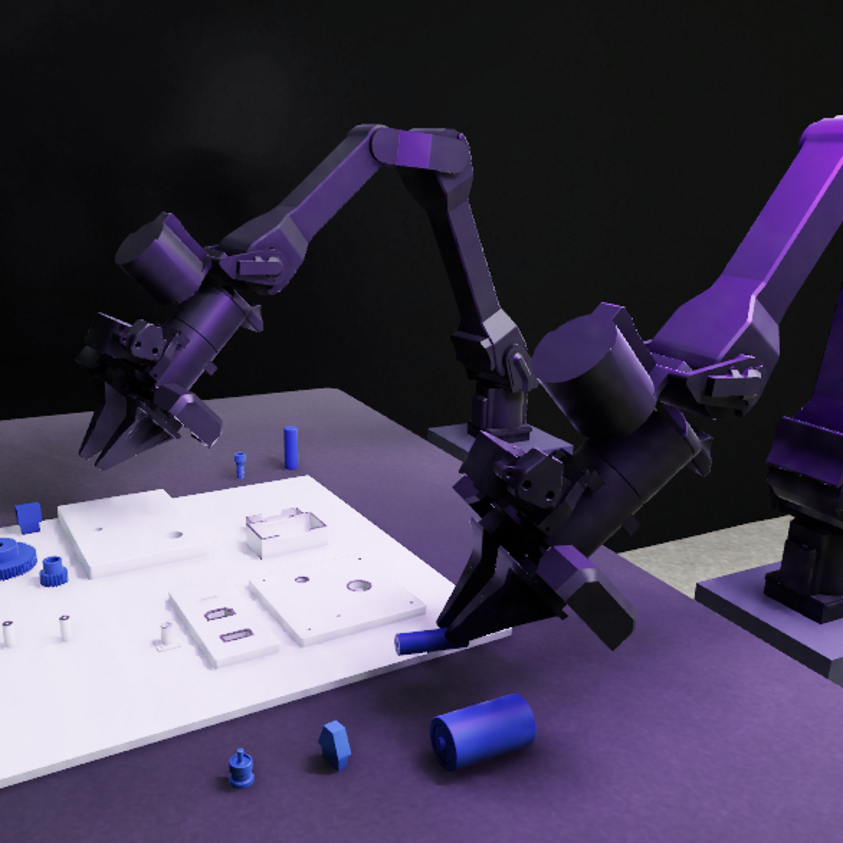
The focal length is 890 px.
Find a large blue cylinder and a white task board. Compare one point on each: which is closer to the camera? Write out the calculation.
Large blue cylinder: pixel (448, 732), depth ≈ 53.2 cm
White task board: pixel (146, 574), depth ≈ 76.7 cm
Comparison: 53.2 < 76.7
Closer to the camera: large blue cylinder
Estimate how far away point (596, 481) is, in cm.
56.8
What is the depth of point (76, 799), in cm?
51.2
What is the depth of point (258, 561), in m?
0.795
